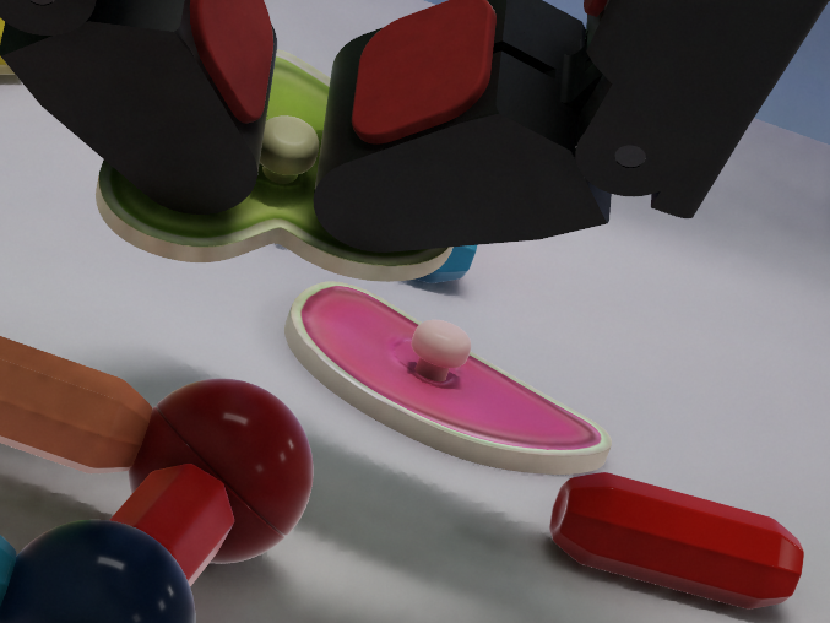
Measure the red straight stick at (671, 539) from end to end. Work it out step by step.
Actual size ≈ 5.3 cm
Opposite edges: (552, 507), (801, 575)
Apparent size = √((801 - 552)² + (575 - 507)²) = 258 px
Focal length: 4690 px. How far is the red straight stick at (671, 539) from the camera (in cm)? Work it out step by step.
Distance from the camera = focal length × actual size / apparent size = 4690 × 5.3 / 258 = 96.3 cm
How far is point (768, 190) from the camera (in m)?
1.234
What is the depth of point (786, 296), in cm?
116.1
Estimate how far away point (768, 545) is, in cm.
96.2
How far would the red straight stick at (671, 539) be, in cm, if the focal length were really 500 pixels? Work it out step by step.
Distance from the camera = focal length × actual size / apparent size = 500 × 5.3 / 258 = 10.3 cm
